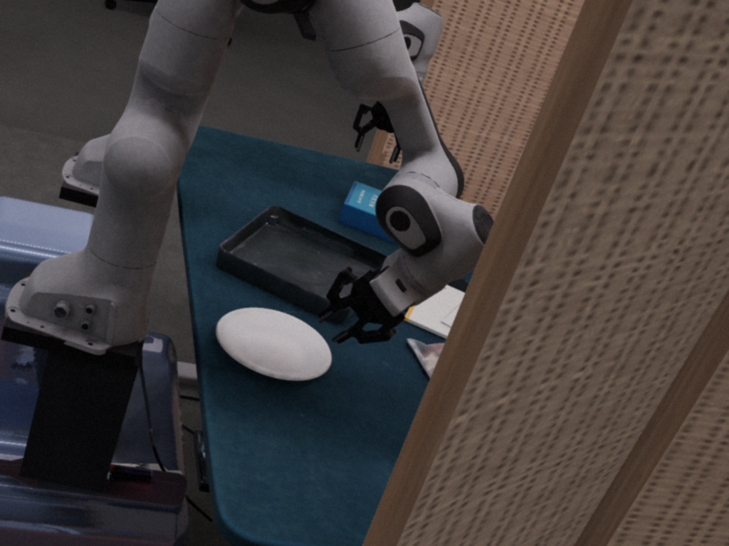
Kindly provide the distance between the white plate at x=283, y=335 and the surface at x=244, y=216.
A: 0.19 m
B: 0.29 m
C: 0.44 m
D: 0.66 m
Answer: C
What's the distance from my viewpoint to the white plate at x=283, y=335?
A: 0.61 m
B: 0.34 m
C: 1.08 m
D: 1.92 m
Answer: D
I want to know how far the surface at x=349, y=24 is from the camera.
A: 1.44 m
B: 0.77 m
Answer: A
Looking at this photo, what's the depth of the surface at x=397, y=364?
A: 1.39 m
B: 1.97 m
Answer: B
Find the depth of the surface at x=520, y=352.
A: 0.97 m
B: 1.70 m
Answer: A
